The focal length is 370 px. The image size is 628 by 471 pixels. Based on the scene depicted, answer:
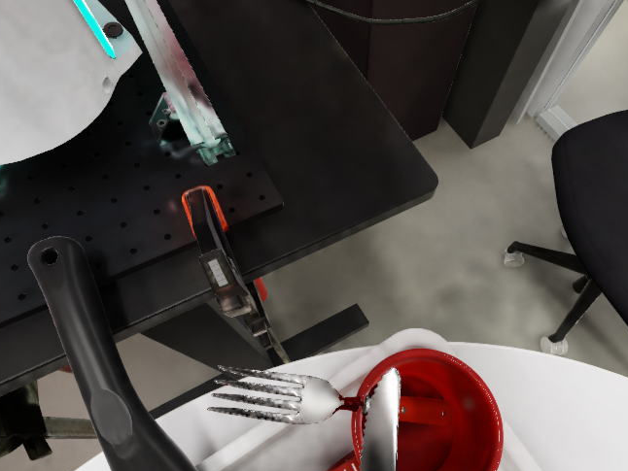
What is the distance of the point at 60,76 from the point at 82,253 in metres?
0.116

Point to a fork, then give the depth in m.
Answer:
[311,406], 0.183 m

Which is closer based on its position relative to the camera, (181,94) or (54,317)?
(54,317)

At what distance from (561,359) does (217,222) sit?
0.308 metres

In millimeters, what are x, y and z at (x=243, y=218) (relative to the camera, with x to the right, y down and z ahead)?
(-52, -11, 303)

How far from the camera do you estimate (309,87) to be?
0.383m

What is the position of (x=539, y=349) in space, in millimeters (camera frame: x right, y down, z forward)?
(662, 334, 966)

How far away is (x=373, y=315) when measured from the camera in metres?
1.052

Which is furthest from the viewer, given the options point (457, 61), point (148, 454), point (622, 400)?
point (457, 61)

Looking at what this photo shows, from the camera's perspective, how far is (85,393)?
0.224 m

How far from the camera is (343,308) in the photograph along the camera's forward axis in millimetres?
1069

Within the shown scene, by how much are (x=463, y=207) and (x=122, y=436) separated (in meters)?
1.195

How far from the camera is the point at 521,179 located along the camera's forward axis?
125.7cm

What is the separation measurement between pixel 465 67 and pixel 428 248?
58.9cm

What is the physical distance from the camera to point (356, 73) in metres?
0.391

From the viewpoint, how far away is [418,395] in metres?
0.275

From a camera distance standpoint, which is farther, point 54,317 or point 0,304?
point 0,304

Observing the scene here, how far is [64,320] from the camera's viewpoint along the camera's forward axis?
238mm
